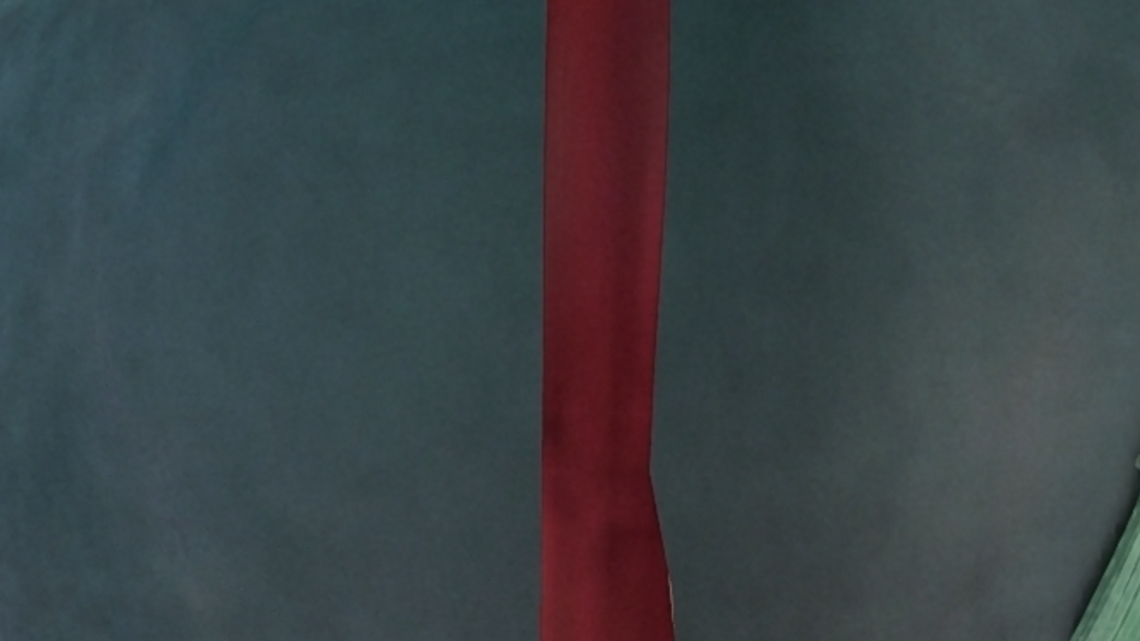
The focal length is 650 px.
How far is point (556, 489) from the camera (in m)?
0.069
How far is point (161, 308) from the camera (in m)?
0.147
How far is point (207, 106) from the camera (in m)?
0.138
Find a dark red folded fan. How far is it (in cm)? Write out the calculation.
Pixel: (605, 269)
Edge pixels: (541, 417), (652, 417)
Size in pixels = 652 - 541 = 111 px
True size ≈ 1.2 cm
Depth = focal length × true size / size in pixels = 650 × 1.2 / 111 = 7.0 cm
